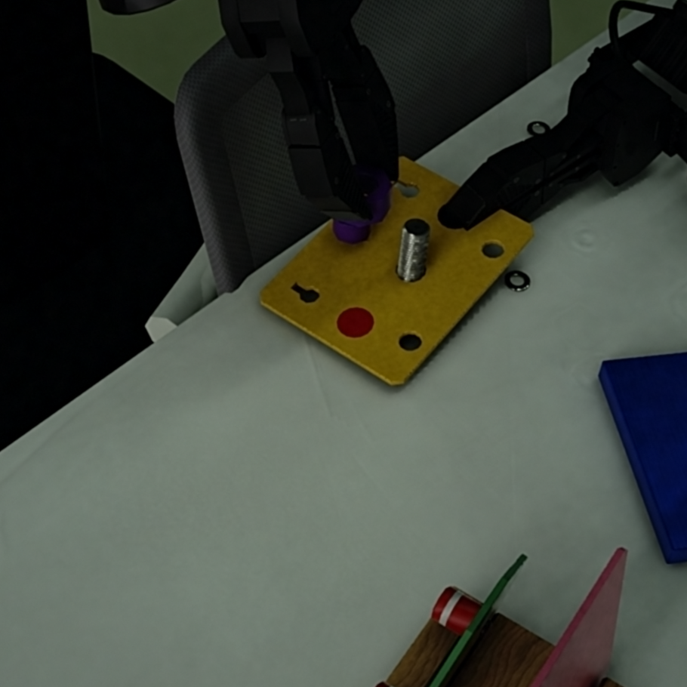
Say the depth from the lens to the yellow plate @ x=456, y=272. 100.7 cm.
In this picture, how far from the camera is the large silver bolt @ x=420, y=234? 97.3 cm.
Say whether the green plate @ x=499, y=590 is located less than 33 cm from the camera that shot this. Nope.
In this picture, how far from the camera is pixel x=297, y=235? 107.6 cm.
